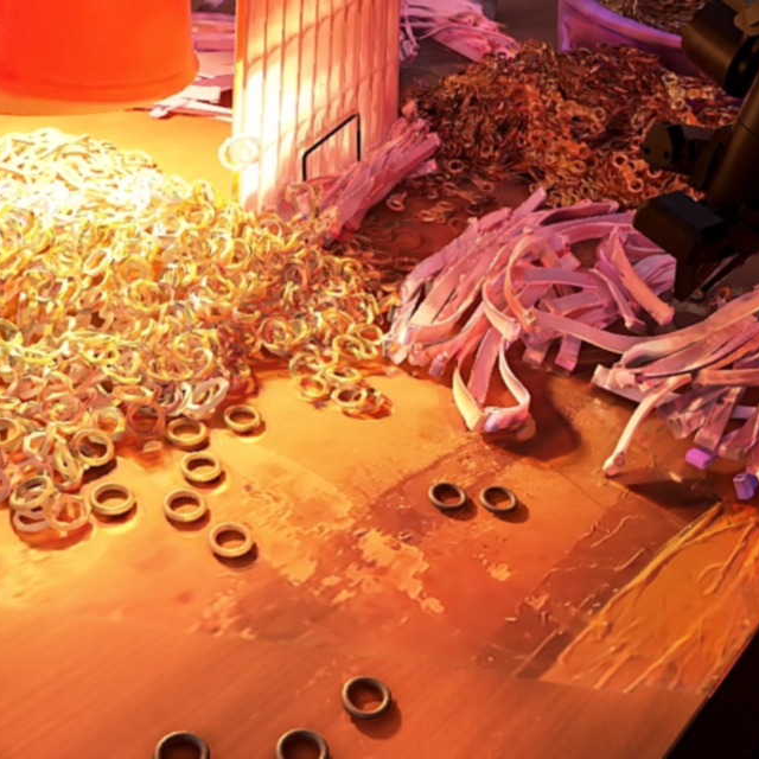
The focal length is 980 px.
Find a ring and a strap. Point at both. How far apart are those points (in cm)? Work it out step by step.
Ring: pixel (351, 682), depth ≈ 56.7 cm
Strap: pixel (649, 300), depth ≈ 95.1 cm
Offset across the image ≈ 34.9 cm
Depth offset = 95.1 - 56.7 = 38.4 cm
Straight-line distance = √(offset across the image² + depth offset²) = √(34.9² + 38.4²) = 51.9 cm
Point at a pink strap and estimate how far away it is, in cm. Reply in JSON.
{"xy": [410, 338], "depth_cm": 83.2}
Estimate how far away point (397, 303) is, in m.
0.90
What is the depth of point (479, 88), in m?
1.27
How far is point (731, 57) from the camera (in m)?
0.72
